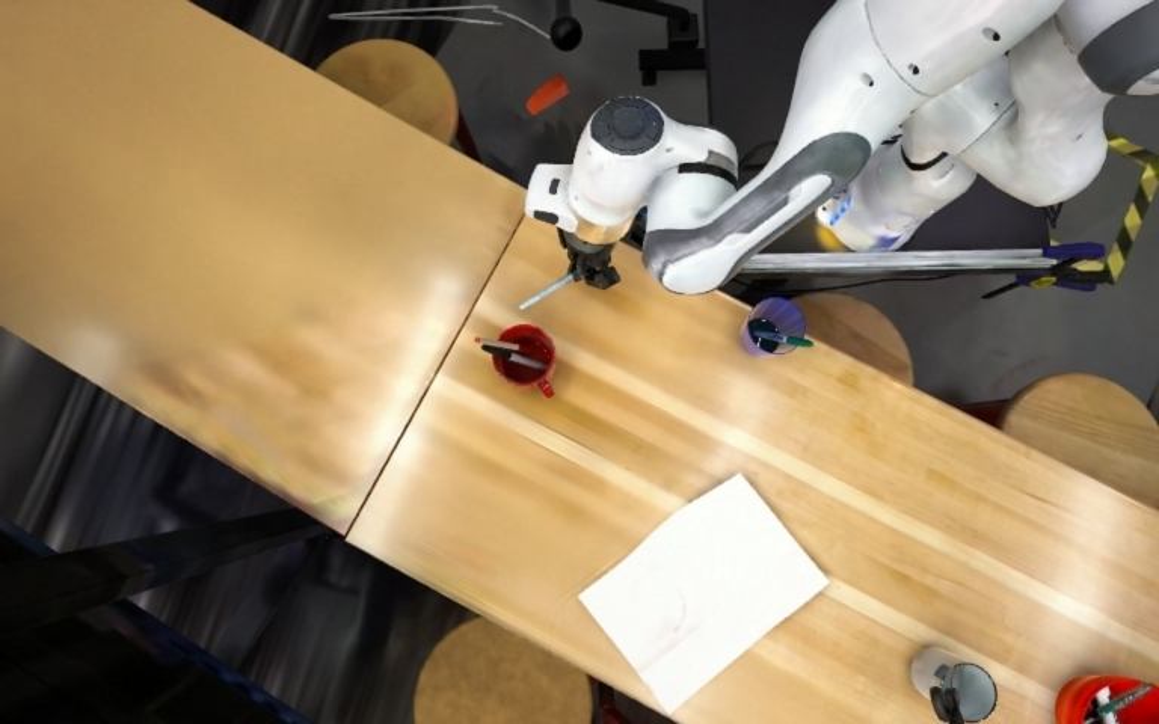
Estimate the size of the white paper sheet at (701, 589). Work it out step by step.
Physical span ≈ 29.5 cm
Edges: (623, 654), (781, 523)
Apparent span = sqrt((781 - 623)^2 + (654 - 523)^2) = 205 px
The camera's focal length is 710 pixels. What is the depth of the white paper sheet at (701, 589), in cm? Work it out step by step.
Depth = focal length * physical span / apparent span = 710 * 29.5 / 205 = 102.2 cm
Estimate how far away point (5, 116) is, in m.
1.129
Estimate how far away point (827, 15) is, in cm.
56.8
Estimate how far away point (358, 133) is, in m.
1.126
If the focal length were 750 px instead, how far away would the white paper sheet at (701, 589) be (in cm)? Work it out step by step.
Depth = focal length * physical span / apparent span = 750 * 29.5 / 205 = 107.9 cm
